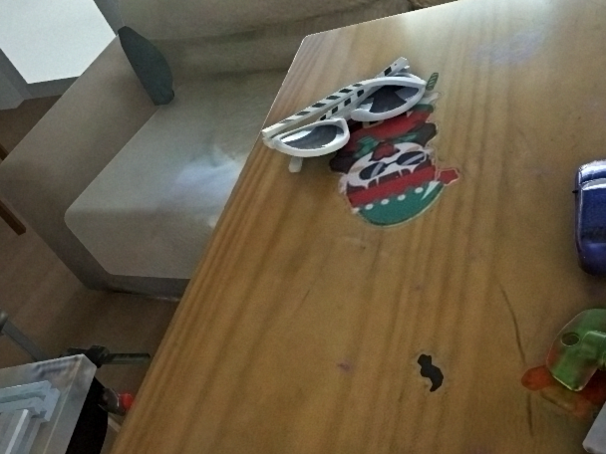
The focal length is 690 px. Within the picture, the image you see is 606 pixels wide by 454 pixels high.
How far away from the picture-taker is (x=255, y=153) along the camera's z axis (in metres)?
0.51

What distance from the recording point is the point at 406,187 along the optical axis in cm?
41.6

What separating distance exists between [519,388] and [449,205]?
12.8 cm

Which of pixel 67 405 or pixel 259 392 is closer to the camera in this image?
pixel 259 392

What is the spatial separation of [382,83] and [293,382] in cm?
23.1

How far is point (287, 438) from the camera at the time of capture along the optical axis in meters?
0.32

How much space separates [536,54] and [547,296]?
20.9 centimetres

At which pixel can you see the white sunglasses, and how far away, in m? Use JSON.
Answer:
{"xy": [382, 99], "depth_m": 0.490}

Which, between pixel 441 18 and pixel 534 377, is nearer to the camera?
pixel 534 377

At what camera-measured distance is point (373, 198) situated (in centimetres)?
42.0

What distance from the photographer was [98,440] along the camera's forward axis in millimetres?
830

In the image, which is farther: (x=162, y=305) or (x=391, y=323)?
(x=162, y=305)

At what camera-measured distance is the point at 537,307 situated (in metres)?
0.32

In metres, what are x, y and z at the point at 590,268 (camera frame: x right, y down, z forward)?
(0.131, 0.019, 0.311)

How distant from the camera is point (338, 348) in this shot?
34.7 cm

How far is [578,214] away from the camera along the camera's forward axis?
1.055ft

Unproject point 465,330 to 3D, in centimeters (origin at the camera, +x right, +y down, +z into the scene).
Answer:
(7.7, 4.9, 32.5)

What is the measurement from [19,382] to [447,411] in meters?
0.68
